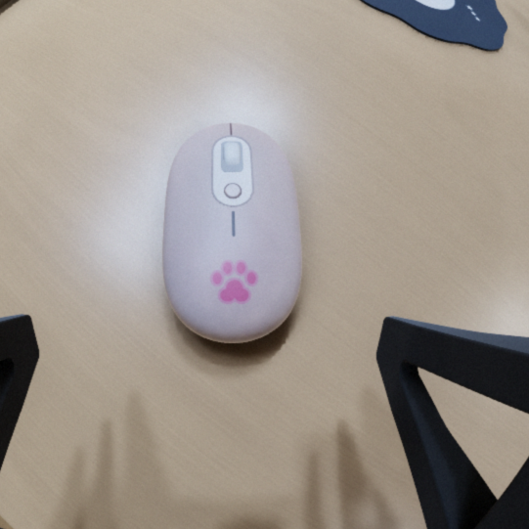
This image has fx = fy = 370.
distance from camera to the pink computer mouse @ (238, 169) (cm)	16.2
true width of the pink computer mouse @ (238, 169) (cm)	5.8
